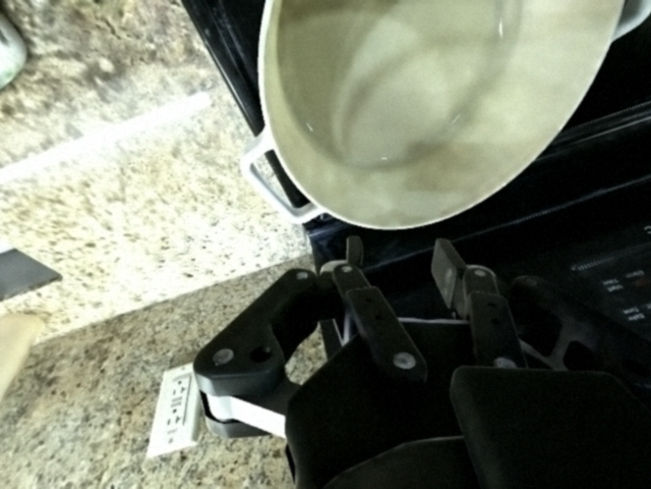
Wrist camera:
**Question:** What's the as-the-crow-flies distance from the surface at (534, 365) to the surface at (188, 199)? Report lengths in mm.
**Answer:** approximately 444 mm

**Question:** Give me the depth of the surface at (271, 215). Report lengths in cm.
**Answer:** approximately 47.5 cm

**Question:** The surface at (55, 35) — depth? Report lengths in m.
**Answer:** approximately 0.287 m

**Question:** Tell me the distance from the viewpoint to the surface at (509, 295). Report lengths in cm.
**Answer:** approximately 11.6 cm

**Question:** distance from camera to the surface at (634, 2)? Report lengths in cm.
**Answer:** approximately 19.2 cm

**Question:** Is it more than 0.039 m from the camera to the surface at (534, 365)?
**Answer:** yes

